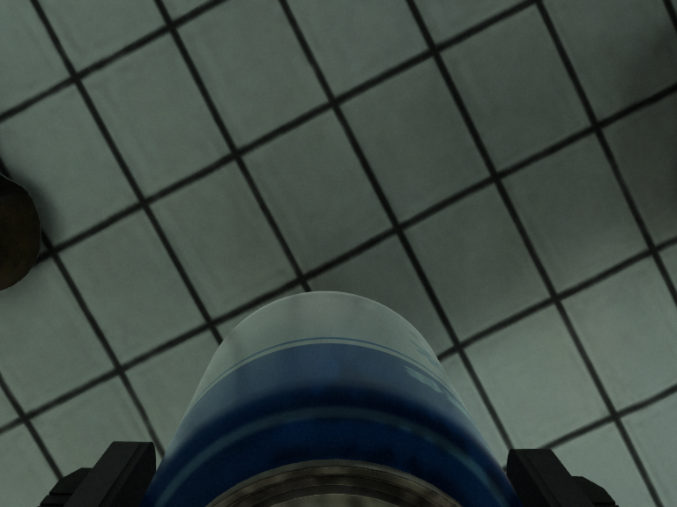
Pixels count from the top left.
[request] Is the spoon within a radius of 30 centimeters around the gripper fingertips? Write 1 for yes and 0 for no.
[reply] 1
